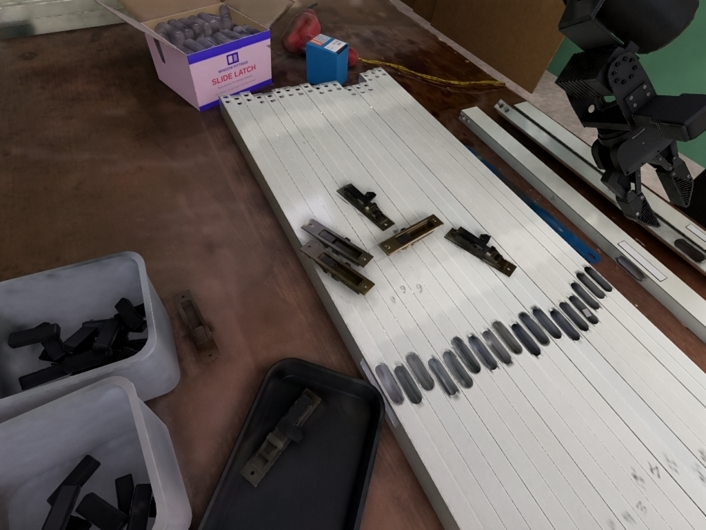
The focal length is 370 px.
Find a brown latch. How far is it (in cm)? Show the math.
Pixel: (319, 231)
Edges: (305, 222), (368, 263)
Size in pixels = √((368 - 305)² + (263 - 222)²) = 75 px
Physical size ≈ 10.3 cm
Depth = focal length · physical size / size in pixels = 370 · 10.3 / 75 = 50.8 cm
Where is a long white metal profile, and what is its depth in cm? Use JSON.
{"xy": [617, 296], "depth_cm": 48.2}
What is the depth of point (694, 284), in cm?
55.7
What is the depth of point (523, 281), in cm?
48.4
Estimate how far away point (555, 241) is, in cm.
52.9
